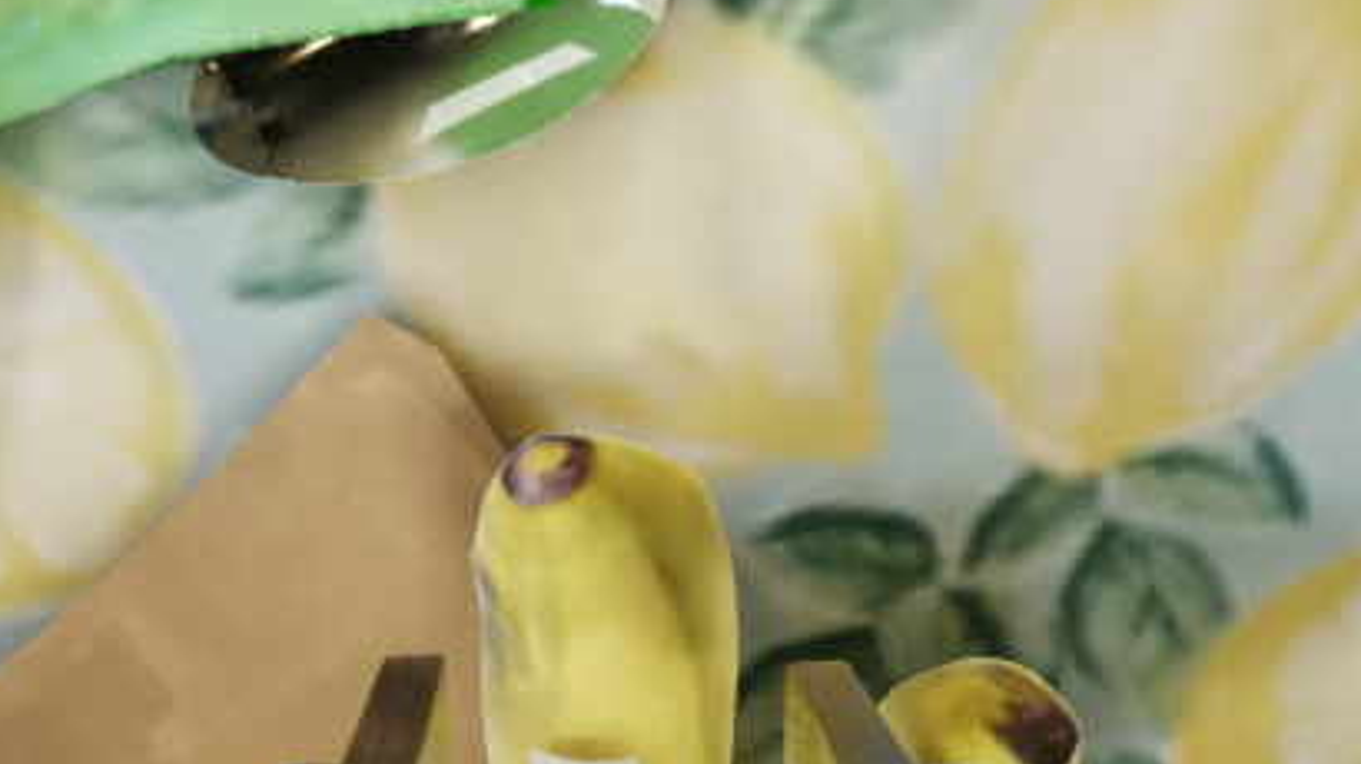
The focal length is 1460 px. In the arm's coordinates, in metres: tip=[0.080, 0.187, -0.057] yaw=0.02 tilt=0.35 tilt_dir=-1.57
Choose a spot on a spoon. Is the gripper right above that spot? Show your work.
Spoon: at (370, 81)
Going straight down, the gripper lands at: (611, 664)
Gap right in the picture ≈ -0.032 m
Gap up in the picture ≈ 0.064 m
Picture right, in the arm's axes = (cos(yaw), sin(yaw)) = (cos(0.02), sin(0.02)) = (1.000, 0.020)
Picture up, in the arm's axes = (-sin(yaw), cos(yaw)) = (-0.020, 1.000)
Move = gap right × picture right + gap up × picture up = -0.032 × (1.000, 0.020) + 0.064 × (-0.020, 1.000) = (-0.033, 0.063) m
Goal = tip + move = (0.080, 0.187) + (-0.033, 0.063) = (0.047, 0.250) m
Distance to move = √((-0.033)² + 0.063²) = 0.071 m
Lined up (within 0.02 m)? 0.071 ≥ 0.02, so no
